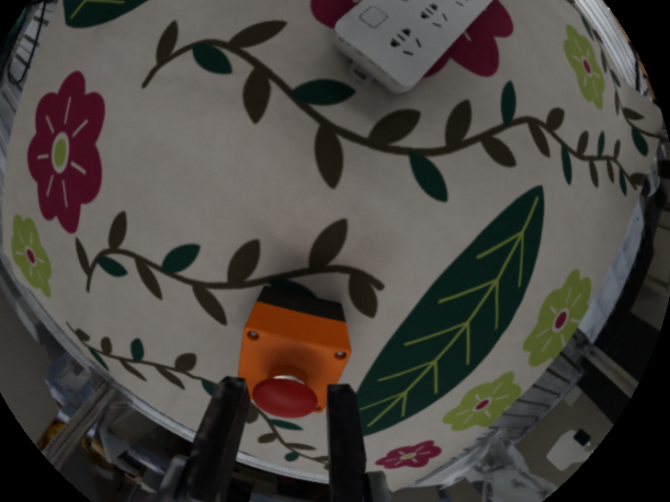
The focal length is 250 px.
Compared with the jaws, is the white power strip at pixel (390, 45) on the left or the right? right
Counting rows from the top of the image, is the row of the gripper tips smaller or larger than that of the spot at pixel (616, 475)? smaller
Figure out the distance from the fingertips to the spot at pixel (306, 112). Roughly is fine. roughly 18 cm
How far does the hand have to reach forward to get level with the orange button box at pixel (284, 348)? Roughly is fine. roughly 6 cm
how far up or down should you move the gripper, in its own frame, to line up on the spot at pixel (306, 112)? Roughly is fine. 14 cm up
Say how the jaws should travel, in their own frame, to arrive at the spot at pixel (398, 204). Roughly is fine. 8 cm to the right, then 7 cm up, then 12 cm forward
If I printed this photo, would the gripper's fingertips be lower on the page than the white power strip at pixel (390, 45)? yes
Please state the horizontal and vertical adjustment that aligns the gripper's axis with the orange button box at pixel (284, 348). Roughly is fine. 1 cm to the left, then 2 cm down
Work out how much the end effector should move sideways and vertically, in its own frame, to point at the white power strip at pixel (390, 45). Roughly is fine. 6 cm to the right, then 18 cm up
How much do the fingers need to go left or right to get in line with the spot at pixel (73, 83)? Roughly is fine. 28 cm to the left
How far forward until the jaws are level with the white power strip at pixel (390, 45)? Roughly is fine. roughly 8 cm
